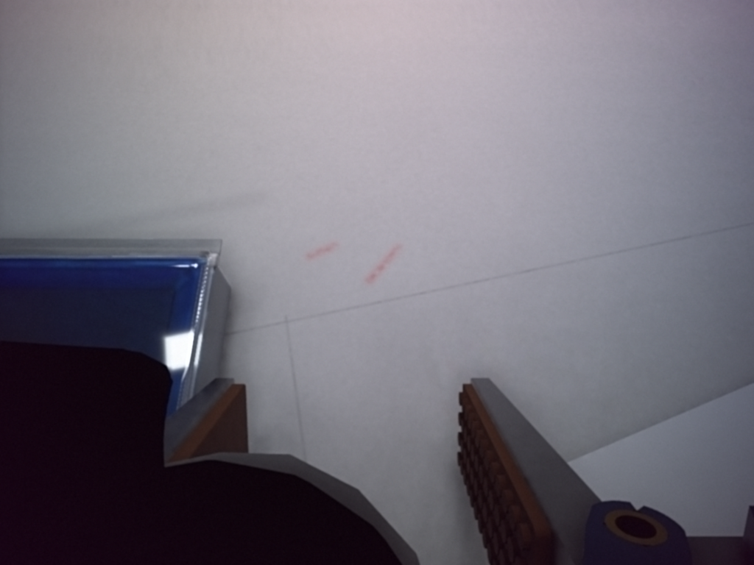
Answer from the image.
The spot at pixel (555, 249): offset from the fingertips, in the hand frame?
right by 6.0 centimetres, then up by 3.7 centimetres, then forward by 4.1 centimetres
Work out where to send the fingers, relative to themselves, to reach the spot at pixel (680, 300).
right by 9.4 centimetres, then up by 2.3 centimetres, then forward by 3.1 centimetres
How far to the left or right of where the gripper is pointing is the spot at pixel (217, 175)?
left by 4.7 centimetres
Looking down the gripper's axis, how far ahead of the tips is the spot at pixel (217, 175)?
5.7 centimetres
